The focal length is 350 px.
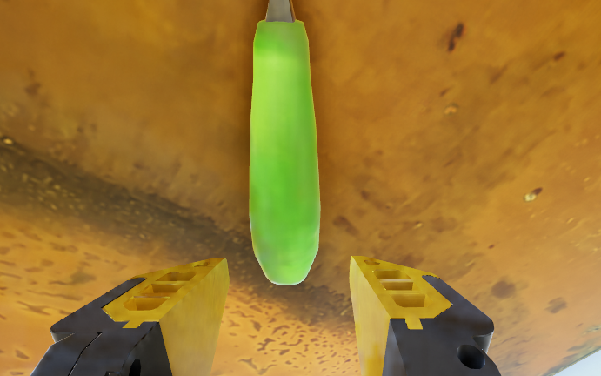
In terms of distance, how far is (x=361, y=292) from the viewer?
126 mm

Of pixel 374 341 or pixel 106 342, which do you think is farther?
pixel 374 341

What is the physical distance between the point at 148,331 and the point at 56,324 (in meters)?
0.024

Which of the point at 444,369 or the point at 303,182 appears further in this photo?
the point at 303,182

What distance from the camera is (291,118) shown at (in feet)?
0.441

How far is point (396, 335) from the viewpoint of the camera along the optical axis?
8.4cm

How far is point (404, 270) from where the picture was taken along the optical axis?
0.127m

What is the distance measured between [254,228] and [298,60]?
7.7cm

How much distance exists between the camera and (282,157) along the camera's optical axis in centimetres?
14.1

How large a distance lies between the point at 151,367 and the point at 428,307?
0.233 feet

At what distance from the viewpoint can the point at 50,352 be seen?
0.076 m

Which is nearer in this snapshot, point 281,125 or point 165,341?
point 165,341

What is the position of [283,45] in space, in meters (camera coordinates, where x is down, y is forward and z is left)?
(-0.049, 0.123, 0.006)

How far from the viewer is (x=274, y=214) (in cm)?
15.4

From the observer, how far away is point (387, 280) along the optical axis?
11.6cm

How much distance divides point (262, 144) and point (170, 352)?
78 millimetres

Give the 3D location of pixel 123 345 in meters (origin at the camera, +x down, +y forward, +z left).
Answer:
(0.034, 0.078, 0.038)
